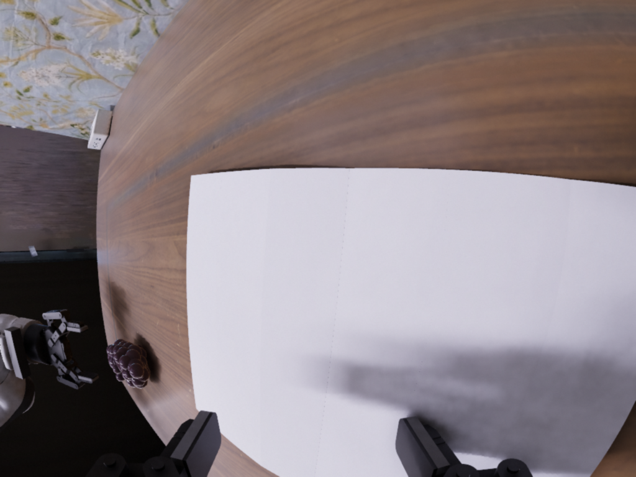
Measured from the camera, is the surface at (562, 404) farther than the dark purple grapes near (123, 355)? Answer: No.
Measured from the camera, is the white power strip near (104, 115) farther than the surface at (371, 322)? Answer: Yes.
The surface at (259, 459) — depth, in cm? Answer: Close to 17.1 centimetres.
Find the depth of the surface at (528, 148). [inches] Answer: 3.2 inches.
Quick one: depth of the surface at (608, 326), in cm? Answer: Roughly 5.7 centimetres from the viewpoint.
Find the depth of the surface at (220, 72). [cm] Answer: Looks like 20.8 centimetres.
